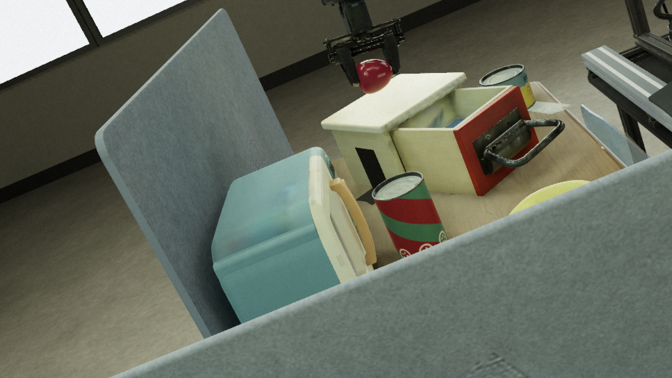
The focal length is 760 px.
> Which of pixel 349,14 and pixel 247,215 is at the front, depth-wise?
Pixel 247,215
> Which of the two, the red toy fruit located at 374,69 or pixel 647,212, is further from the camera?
The red toy fruit located at 374,69
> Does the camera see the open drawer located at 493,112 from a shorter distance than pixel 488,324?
Nope
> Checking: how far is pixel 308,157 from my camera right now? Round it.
76 cm
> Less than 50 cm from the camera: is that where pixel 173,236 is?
Nope
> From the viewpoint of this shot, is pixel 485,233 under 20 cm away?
Nope
